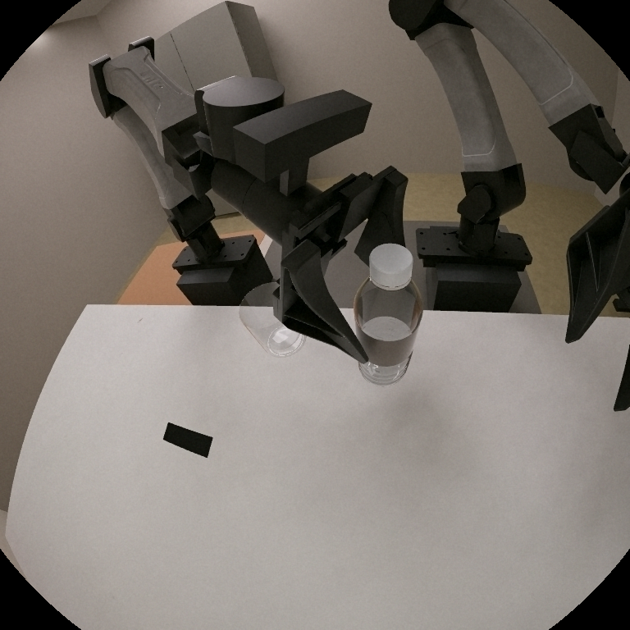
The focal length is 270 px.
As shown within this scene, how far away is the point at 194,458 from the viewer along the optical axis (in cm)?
28.7

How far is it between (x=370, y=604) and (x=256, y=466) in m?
0.204

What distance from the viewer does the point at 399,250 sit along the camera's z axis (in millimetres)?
173

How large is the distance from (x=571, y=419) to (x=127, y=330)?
753 millimetres

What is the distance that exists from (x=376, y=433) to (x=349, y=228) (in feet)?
0.685

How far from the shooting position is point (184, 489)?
0.862ft

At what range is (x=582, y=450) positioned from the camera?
0.567 ft

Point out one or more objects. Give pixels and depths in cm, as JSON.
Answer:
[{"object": "clear bottle", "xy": [389, 328], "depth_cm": 19.2}]

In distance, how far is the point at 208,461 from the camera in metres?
0.282

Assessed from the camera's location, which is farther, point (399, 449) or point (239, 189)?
point (399, 449)

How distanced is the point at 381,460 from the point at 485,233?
1.084 feet

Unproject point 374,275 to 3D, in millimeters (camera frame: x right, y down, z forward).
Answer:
(39, -26, 175)

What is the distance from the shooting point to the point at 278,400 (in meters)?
0.316

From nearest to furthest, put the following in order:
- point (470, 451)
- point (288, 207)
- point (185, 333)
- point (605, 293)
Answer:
point (605, 293) → point (288, 207) → point (470, 451) → point (185, 333)

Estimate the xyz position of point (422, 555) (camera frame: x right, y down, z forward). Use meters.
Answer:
(0.105, 0.234, 0.173)

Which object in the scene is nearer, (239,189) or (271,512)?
(239,189)

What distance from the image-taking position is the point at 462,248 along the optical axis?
365 mm

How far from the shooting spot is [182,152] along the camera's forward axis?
0.201 meters
